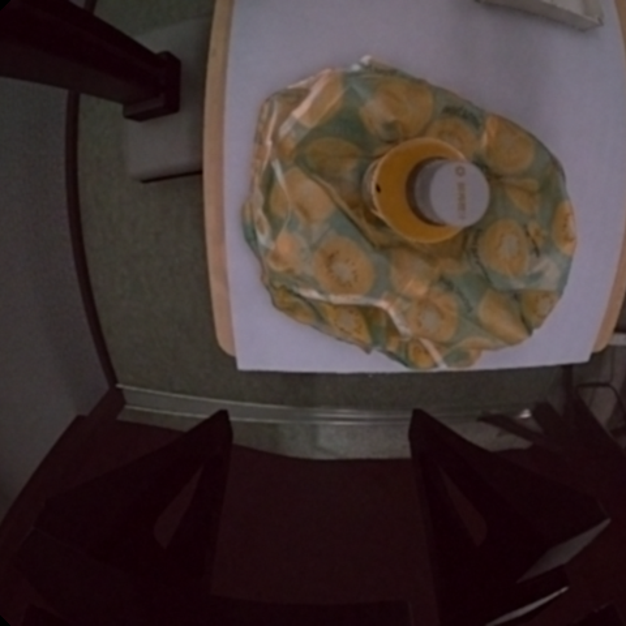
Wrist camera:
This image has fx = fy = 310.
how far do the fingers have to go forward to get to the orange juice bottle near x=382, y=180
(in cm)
It's 7.7 centimeters.
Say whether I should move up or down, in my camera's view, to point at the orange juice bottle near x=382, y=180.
Up, in the camera frame.
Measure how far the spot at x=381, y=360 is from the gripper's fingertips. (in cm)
That's about 23.3 centimeters.
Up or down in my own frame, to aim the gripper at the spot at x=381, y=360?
It's down.
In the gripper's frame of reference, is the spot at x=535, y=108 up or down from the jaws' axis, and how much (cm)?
It's 19.2 centimeters up.
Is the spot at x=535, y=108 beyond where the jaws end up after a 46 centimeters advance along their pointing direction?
no
